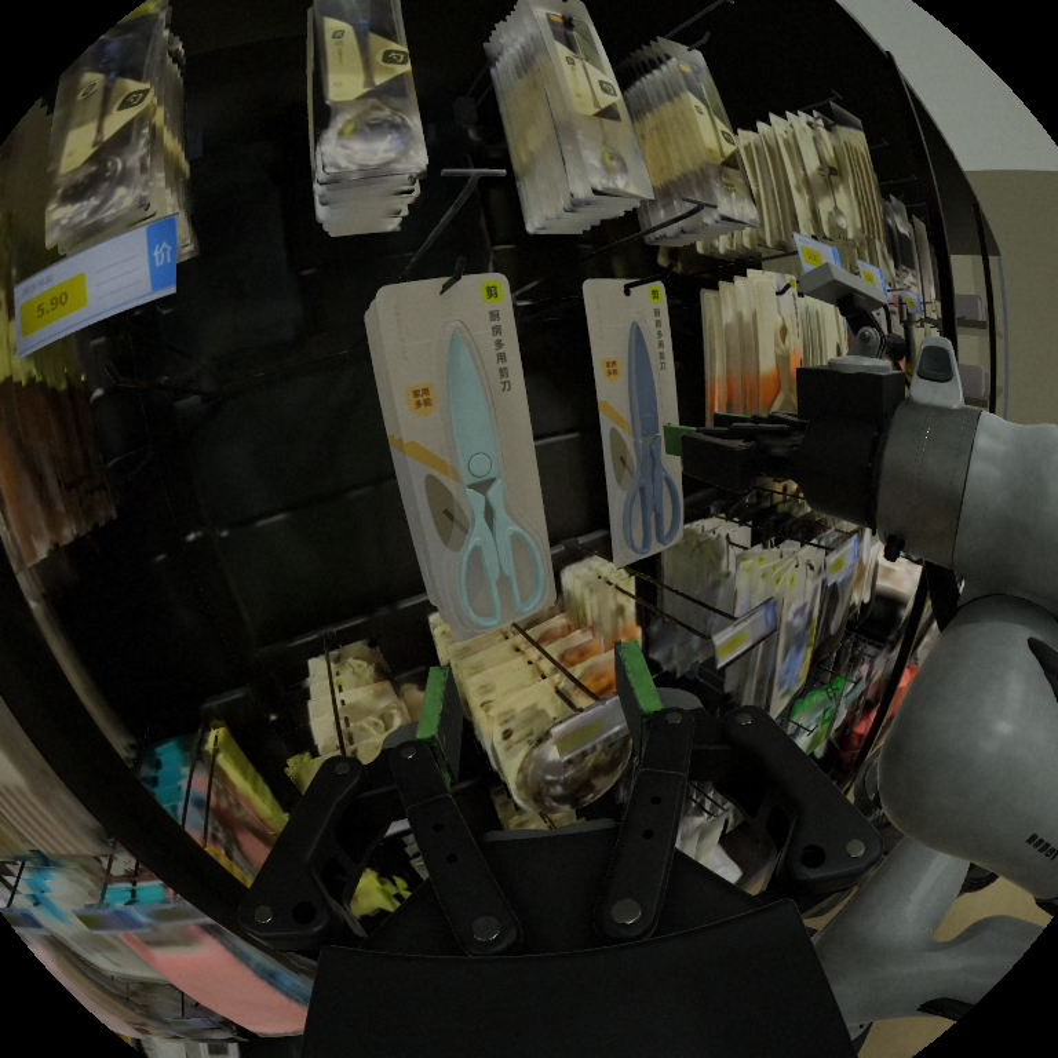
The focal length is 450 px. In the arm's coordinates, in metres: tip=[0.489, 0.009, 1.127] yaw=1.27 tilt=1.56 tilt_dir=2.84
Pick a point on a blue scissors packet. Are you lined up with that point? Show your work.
Blue scissors packet: at (641, 518)
Where the gripper would land if lowered straight down: (608, 1019)
Offset right in the image ~ 0.112 m
Offset up in the image ~ 0.267 m
Image right, in the arm's axes = (cos(yaw), sin(yaw)) = (cos(1.27), sin(1.27)) = (0.296, 0.955)
Image up, in the arm's axes = (-sin(yaw), cos(yaw)) = (-0.955, 0.296)
Move = offset right * image right + offset up * image up = 0.112 * (0.296, 0.955) + 0.267 * (-0.955, 0.296) = (-0.222, 0.186) m
New position = tip + move = (0.489, 0.009) + (-0.222, 0.186) = (0.267, 0.195) m
Distance to move = sqrt((-0.222)**2 + 0.186**2) = 0.290 m
Lined up (within 0.02 m)? 0.290 >= 0.02, so no
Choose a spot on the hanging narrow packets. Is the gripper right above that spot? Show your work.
Hanging narrow packets: at (343, 128)
Where the gripper would land if lowered straight down: (608, 1019)
Offset right in the image ~ -0.066 m
Offset up in the image ~ 0.127 m
Image right, in the arm's axes = (cos(yaw), sin(yaw)) = (cos(1.27), sin(1.27)) = (0.296, 0.955)
Image up, in the arm's axes = (-sin(yaw), cos(yaw)) = (-0.955, 0.296)
Move = offset right * image right + offset up * image up = -0.066 * (0.296, 0.955) + 0.127 * (-0.955, 0.296) = (-0.141, -0.025) m
New position = tip + move = (0.489, 0.009) + (-0.141, -0.025) = (0.348, -0.016) m
Distance to move = sqrt((-0.141)**2 + (-0.025)**2) = 0.143 m
Lined up (within 0.02 m)? 0.143 >= 0.02, so no
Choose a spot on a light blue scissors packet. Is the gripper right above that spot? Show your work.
Light blue scissors packet: at (506, 576)
Where the gripper would land if lowered straight down: (608, 1019)
Offset right in the image ~ -0.020 m
Offset up in the image ~ 0.184 m
Image right, in the arm's axes = (cos(yaw), sin(yaw)) = (cos(1.27), sin(1.27)) = (0.296, 0.955)
Image up, in the arm's axes = (-sin(yaw), cos(yaw)) = (-0.955, 0.296)
Move = offset right * image right + offset up * image up = -0.020 * (0.296, 0.955) + 0.184 * (-0.955, 0.296) = (-0.182, 0.035) m
New position = tip + move = (0.489, 0.009) + (-0.182, 0.035) = (0.307, 0.044) m
Distance to move = sqrt((-0.182)**2 + 0.035**2) = 0.185 m
Lined up (within 0.02 m)? 0.185 >= 0.02, so no
